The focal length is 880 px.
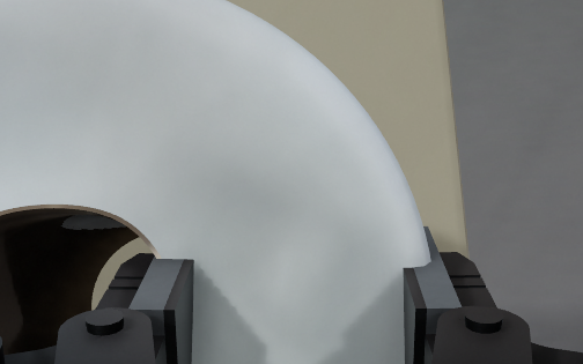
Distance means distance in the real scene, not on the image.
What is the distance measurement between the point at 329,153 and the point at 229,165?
1.6 centimetres

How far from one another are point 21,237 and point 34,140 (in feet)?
0.089

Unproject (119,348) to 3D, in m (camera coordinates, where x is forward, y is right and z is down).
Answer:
(0.110, -0.022, 0.021)

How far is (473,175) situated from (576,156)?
0.474 feet

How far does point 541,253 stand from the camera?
3.749ft

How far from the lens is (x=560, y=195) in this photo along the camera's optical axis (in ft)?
3.868

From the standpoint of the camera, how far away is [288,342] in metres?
0.137

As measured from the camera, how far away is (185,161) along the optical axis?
14.1 centimetres

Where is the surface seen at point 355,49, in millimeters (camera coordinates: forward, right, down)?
(346, 25, -52)

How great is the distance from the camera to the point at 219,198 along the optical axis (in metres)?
0.140

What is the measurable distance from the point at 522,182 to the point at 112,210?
1110 mm

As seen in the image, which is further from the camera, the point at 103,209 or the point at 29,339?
the point at 29,339

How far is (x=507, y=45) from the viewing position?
1.307 metres

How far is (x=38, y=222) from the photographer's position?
6.20 inches

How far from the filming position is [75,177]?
0.143m

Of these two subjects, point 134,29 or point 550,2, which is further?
point 550,2

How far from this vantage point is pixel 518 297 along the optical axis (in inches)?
44.00

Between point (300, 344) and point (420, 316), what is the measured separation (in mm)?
23

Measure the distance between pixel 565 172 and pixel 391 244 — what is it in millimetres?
1118

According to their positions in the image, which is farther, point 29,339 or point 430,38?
point 430,38

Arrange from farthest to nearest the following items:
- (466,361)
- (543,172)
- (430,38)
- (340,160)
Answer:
1. (543,172)
2. (430,38)
3. (340,160)
4. (466,361)

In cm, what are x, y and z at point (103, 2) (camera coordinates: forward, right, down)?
(14.4, -3.1, -2.9)

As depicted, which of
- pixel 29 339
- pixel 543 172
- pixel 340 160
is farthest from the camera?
pixel 543 172
